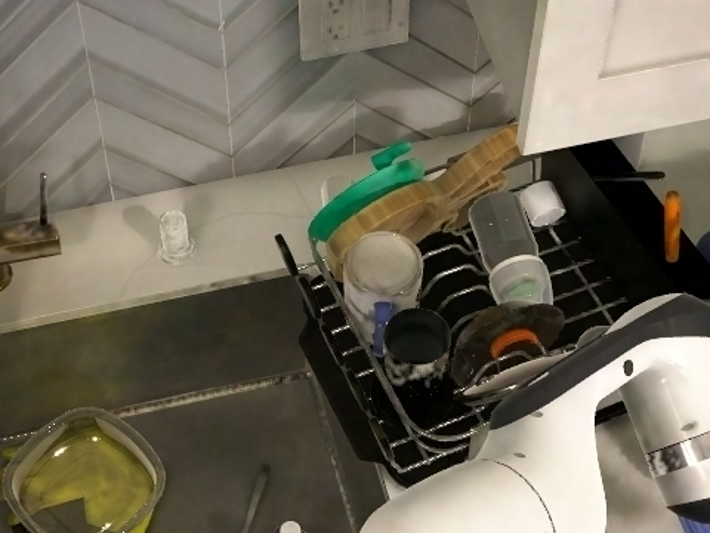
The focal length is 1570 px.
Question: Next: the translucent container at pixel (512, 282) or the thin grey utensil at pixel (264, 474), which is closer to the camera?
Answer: translucent container

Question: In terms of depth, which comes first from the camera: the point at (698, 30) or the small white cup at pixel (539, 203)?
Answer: point at (698, 30)

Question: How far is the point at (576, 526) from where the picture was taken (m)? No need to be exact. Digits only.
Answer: 1.1

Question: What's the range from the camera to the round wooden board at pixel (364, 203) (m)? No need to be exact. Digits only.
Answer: 1.6

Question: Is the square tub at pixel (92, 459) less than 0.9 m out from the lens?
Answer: no

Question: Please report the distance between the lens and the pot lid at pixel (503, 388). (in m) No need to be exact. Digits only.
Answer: 1.5

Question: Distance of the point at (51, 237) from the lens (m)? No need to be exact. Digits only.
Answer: 1.7

